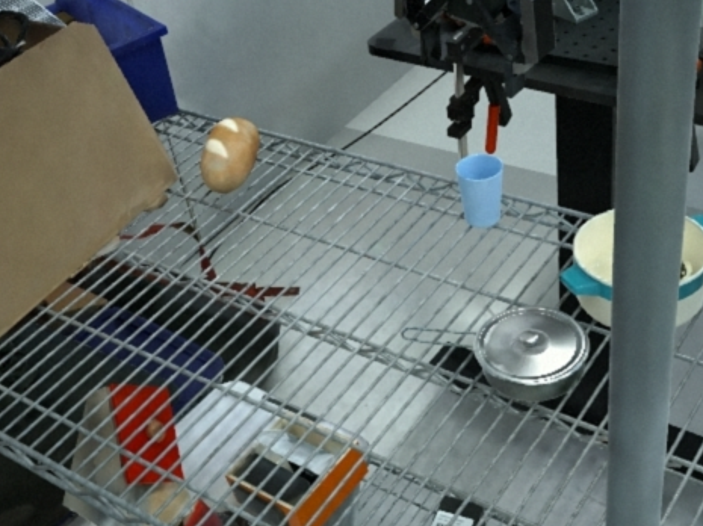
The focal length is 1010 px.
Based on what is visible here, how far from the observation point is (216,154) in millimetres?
1180

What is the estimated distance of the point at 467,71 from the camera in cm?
130.3

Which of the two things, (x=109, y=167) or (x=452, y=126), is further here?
(x=452, y=126)

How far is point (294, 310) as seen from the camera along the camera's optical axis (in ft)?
7.073

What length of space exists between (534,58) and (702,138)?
176.8cm

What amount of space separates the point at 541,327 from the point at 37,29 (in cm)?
69.1

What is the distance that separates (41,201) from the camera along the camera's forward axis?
1097 mm

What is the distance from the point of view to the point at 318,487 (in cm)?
128.4

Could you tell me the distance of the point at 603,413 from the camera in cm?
164.4

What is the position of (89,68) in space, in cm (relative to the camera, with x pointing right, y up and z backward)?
(-29.8, 22.1, -115.4)

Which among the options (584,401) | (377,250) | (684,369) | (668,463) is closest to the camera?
(668,463)

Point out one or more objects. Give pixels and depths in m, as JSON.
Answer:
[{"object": "blue cup", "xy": [481, 195], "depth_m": 1.053}, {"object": "silver pot lid", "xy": [528, 330], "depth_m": 0.893}]

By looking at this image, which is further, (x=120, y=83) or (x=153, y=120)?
(x=153, y=120)

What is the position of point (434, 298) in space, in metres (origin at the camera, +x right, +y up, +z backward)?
(0.174, -0.075, -2.123)

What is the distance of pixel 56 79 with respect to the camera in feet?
3.689

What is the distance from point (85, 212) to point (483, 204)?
441 mm

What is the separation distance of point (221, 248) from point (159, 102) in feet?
3.457

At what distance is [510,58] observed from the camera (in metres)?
0.848
